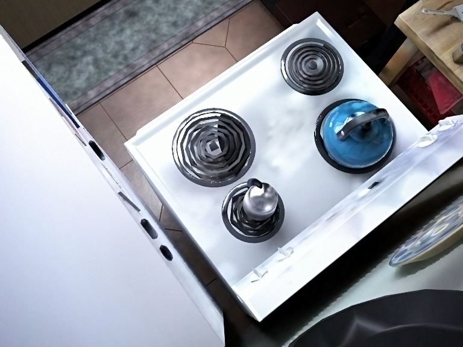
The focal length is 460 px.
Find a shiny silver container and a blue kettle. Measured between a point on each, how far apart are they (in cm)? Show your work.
Shiny silver container: at (255, 208), depth ≈ 119.9 cm
Blue kettle: at (346, 155), depth ≈ 129.0 cm
Gap in the image plane ≈ 29.7 cm
Depth gap = 129.0 − 119.9 = 9.1 cm
Straight-line distance = √(gap in the image plane² + depth gap²) = √(29.7² + 9.1²) = 31.1 cm
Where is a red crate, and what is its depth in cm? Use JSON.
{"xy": [407, 75], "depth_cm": 202.1}
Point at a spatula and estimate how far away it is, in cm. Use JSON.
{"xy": [457, 11], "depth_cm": 151.9}
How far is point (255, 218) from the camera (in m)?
1.29
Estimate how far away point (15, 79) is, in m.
0.64
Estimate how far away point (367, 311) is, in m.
0.50
